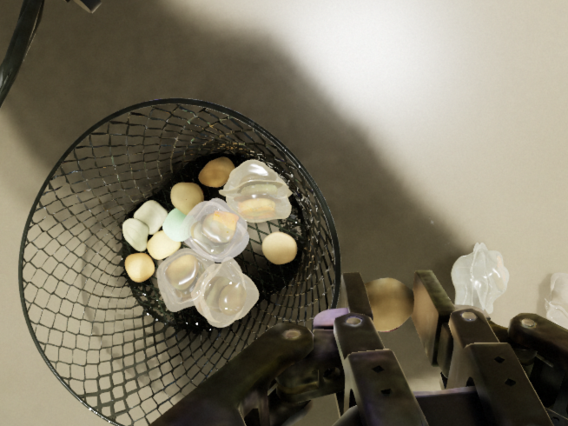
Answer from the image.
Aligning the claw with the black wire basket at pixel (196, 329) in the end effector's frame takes 12 cm to the left and 10 cm down.
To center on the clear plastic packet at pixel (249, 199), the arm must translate left.
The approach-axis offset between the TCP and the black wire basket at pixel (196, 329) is 13 cm.
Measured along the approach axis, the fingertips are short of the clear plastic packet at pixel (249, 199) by 11 cm.
